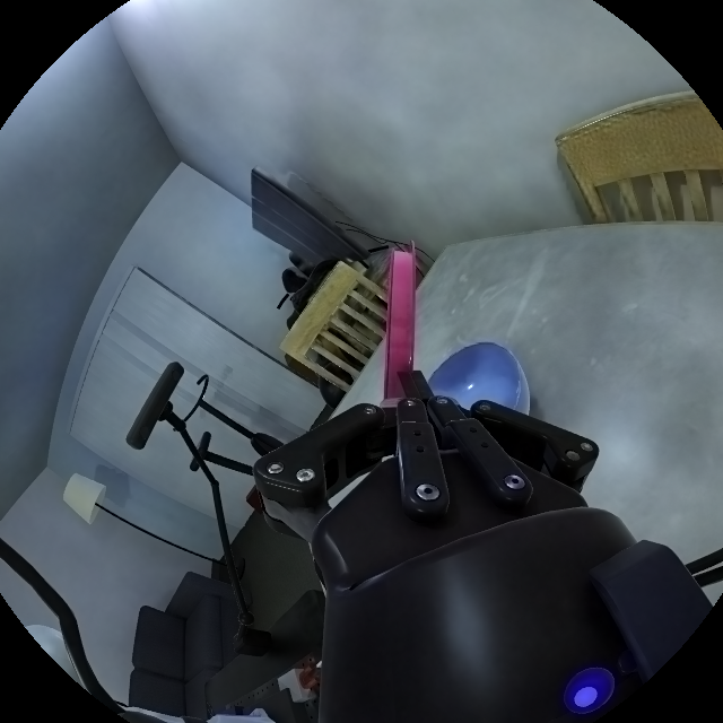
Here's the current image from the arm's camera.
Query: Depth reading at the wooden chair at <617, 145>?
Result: roughly 22.8 centimeters
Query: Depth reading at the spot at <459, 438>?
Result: roughly 9.3 centimeters
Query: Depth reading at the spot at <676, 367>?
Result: roughly 17.2 centimeters
